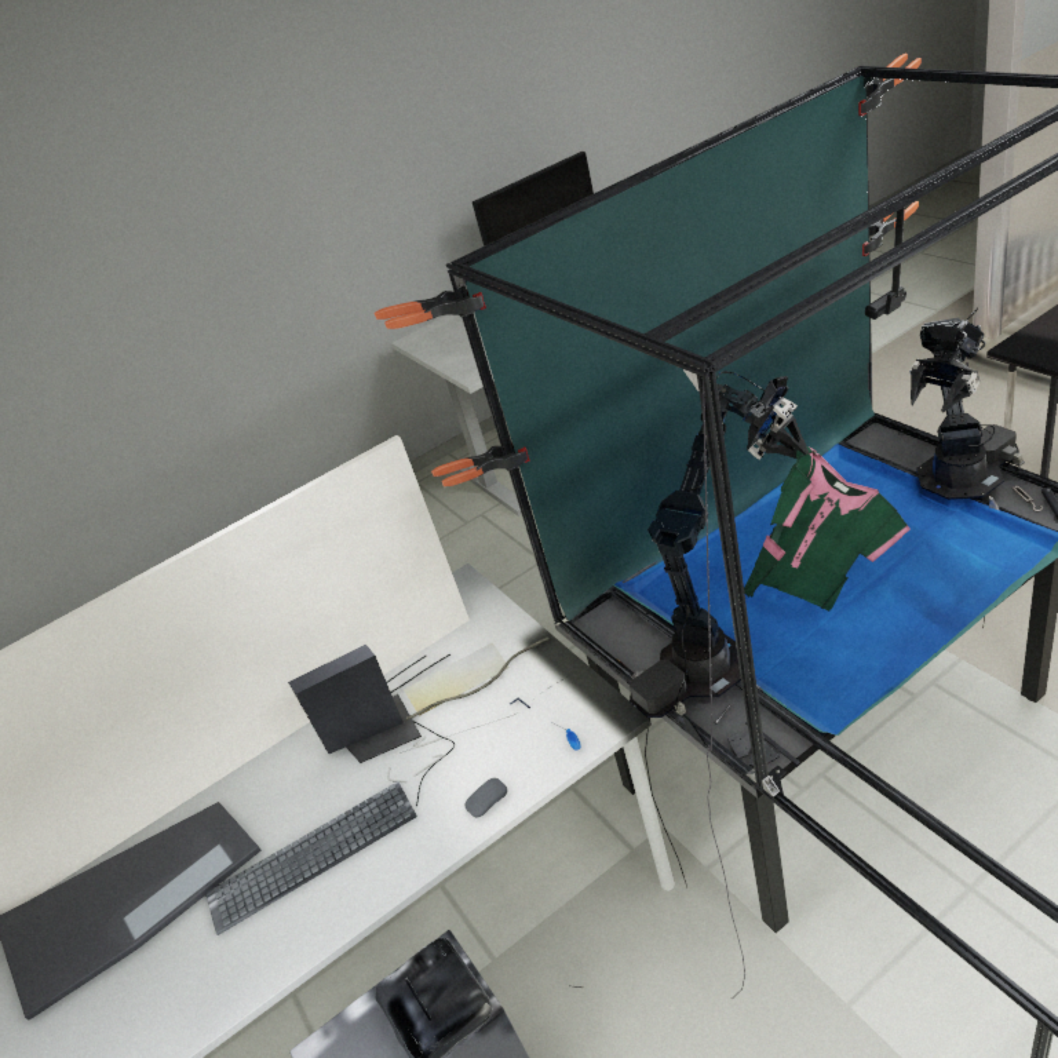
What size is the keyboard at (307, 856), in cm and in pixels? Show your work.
True size ≈ 48.5 cm
Edges: (210, 914), (407, 798)
Size in pixels = √((407 − 210)² + (914 − 798)²) = 229 px
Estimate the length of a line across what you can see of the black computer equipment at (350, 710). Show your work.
True size ≈ 20.5 cm
Edges: (315, 730), (389, 690)
Size in pixels = √((389 − 315)² + (730 − 690)²) = 84 px
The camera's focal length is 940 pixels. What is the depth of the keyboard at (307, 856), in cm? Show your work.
Distance from the camera = focal length × true size ÷ size in pixels = 940 × 48.5 ÷ 229 = 199.1 cm
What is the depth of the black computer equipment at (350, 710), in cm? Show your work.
Distance from the camera = focal length × true size ÷ size in pixels = 940 × 20.5 ÷ 84 = 229.4 cm
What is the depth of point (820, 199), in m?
2.383
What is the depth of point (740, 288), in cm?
151.8
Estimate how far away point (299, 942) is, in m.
1.956
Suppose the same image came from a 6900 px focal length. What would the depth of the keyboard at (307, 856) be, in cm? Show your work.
Distance from the camera = focal length × true size ÷ size in pixels = 6900 × 48.5 ÷ 229 = 1461.4 cm
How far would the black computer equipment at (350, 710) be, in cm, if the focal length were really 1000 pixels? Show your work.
Distance from the camera = focal length × true size ÷ size in pixels = 1000 × 20.5 ÷ 84 = 244.0 cm
